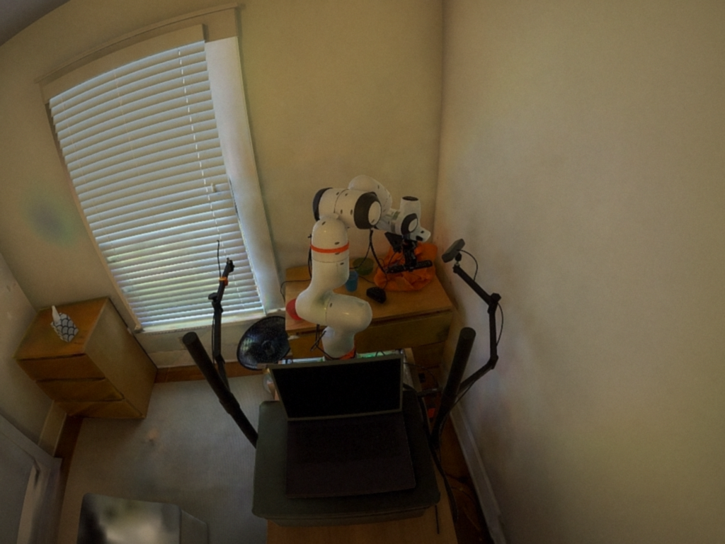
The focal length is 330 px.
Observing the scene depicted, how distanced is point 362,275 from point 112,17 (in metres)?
1.858

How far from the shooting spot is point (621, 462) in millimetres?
539

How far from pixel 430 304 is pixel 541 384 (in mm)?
707

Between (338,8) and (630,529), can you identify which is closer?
(630,529)

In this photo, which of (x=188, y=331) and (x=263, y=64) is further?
(x=188, y=331)

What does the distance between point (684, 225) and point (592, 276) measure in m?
0.306

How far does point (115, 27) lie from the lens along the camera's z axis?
87.9 cm

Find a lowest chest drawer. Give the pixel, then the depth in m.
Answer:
(126, 405), 1.642 m

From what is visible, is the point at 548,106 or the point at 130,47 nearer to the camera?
the point at 548,106

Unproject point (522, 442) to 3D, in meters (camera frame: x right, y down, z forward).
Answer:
(0.617, 0.658, 1.046)

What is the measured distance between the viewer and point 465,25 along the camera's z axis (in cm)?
100.5

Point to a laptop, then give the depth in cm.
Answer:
(331,435), 86.5 cm

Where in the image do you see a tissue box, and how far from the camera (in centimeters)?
(67, 334), 133.2 centimeters

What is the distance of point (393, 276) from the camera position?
168.7 centimetres

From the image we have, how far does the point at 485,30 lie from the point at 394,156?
786mm

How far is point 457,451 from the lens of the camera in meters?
1.644

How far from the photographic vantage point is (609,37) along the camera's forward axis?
0.431 meters

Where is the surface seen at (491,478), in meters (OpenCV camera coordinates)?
(0.636, 1.016, 1.307)

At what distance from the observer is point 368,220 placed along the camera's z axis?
35.32 inches

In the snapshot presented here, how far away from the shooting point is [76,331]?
1403 millimetres
